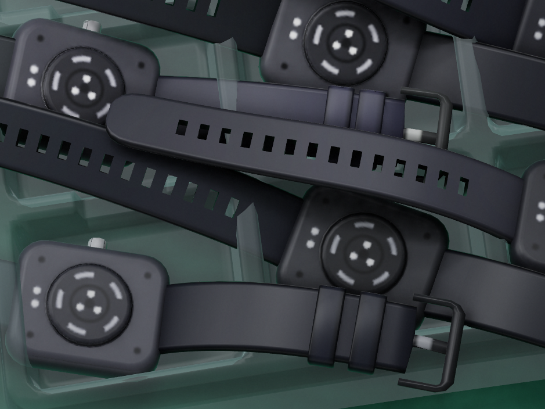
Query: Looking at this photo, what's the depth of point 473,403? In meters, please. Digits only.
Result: 0.831
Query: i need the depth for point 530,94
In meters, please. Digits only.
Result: 0.828
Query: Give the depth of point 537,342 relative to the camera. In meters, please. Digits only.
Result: 0.807
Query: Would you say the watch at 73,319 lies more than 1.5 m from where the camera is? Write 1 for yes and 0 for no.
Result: 0
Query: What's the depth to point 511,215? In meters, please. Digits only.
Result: 0.822
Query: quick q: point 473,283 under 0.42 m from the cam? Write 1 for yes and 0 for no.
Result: 0
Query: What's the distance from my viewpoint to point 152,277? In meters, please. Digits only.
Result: 0.827
